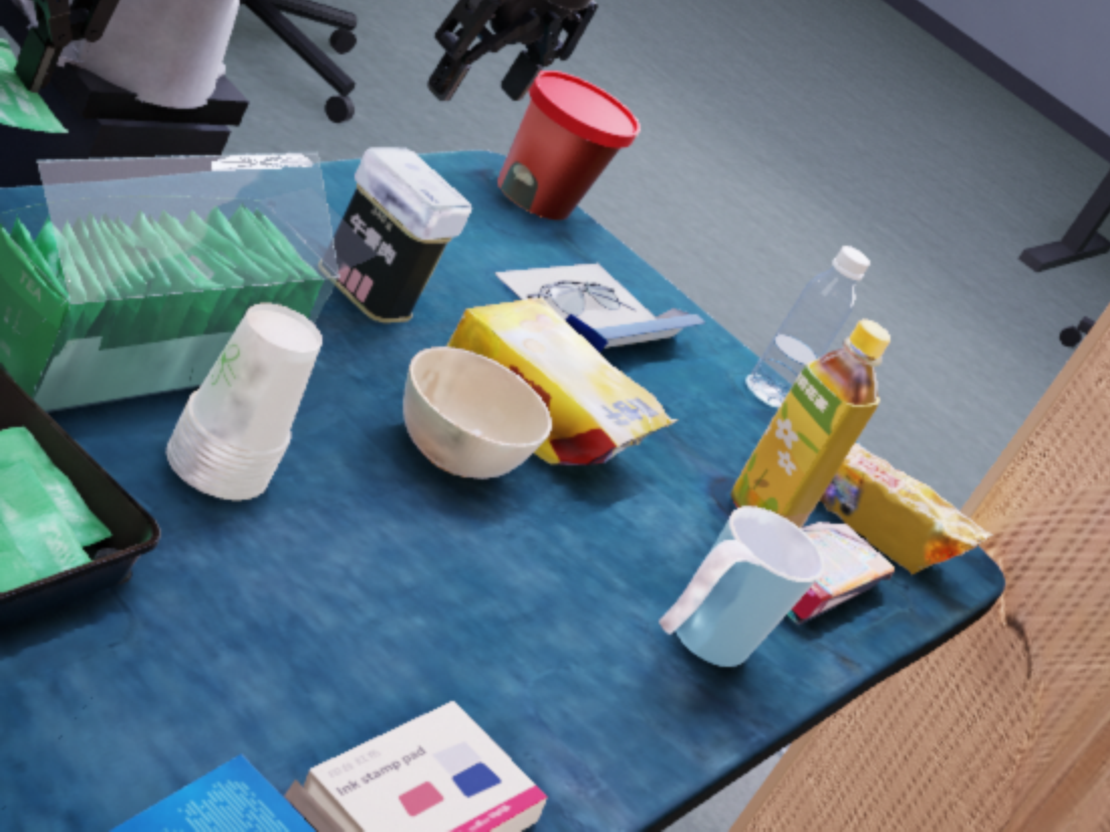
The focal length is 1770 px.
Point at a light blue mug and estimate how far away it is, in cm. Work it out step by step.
Pixel: (756, 546)
Edges: (691, 650), (793, 523)
Apparent span = √((793 − 691)² + (650 − 523)²) = 163 px
Physical span ≈ 12.0 cm
Distance = focal length × physical span ÷ apparent span = 1770 × 12.0 ÷ 163 = 130.3 cm
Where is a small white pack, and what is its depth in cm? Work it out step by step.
Pixel: (383, 178)
Edges: (366, 151), (459, 234)
Apparent span = √((459 − 366)² + (234 − 151)²) = 125 px
Physical span ≈ 10.2 cm
Distance = focal length × physical span ÷ apparent span = 1770 × 10.2 ÷ 125 = 144.4 cm
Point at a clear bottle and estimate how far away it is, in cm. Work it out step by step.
Pixel: (822, 313)
Edges: (763, 400), (847, 270)
Apparent span = √((847 − 763)² + (400 − 270)²) = 155 px
Physical span ≈ 15.4 cm
Distance = focal length × physical span ÷ apparent span = 1770 × 15.4 ÷ 155 = 175.9 cm
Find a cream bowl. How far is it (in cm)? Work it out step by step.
Pixel: (468, 413)
Edges: (405, 383), (536, 449)
Apparent span = √((536 − 405)² + (449 − 383)²) = 147 px
Physical span ≈ 11.0 cm
Distance = focal length × physical span ÷ apparent span = 1770 × 11.0 ÷ 147 = 132.4 cm
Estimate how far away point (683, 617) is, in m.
1.247
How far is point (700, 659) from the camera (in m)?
1.307
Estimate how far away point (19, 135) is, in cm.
161.4
